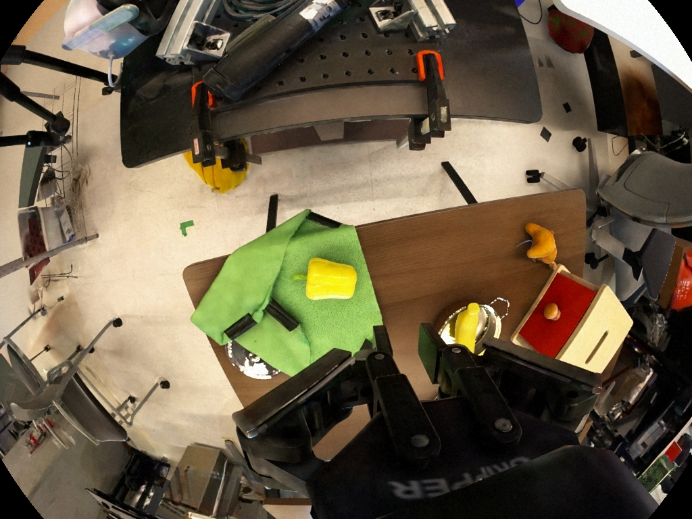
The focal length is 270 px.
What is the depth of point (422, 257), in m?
0.339
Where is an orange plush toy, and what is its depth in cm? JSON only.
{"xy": [544, 237], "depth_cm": 29.4}
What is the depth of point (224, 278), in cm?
33.2
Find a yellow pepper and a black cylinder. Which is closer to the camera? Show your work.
Yellow pepper: at (343, 279), depth ~ 30.0 cm
Black cylinder: at (307, 19), depth ~ 19.9 cm
Depths: 19.9 < 30.0
Closer: black cylinder
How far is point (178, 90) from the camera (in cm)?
26.5
